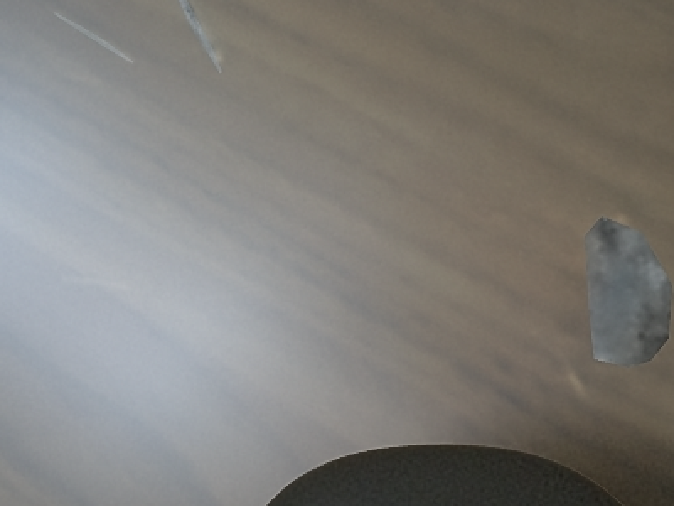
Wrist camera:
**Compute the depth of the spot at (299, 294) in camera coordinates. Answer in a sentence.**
The depth of the spot at (299, 294) is 20.5 cm.

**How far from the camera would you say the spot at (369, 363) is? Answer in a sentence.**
From where the picture was taken, the spot at (369, 363) is about 20.3 cm away.

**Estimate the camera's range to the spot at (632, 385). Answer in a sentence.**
Looking through the camera, the spot at (632, 385) is about 19.6 cm away.

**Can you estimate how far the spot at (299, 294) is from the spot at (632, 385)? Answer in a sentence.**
The straight-line distance between the spot at (632, 385) and the spot at (299, 294) is 6.4 cm.

